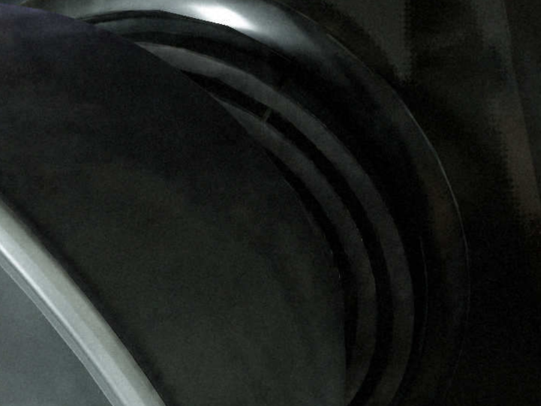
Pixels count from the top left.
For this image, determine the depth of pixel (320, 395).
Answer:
97 mm from the camera.
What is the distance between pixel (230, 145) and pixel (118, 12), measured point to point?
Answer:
About 97 mm apart.
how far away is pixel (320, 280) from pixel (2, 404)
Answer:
Roughly 126 mm.
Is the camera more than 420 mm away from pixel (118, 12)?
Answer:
no
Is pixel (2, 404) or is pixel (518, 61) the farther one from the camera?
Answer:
I'd go with pixel (2, 404).
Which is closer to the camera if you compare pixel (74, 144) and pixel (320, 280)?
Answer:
Closer: pixel (74, 144)
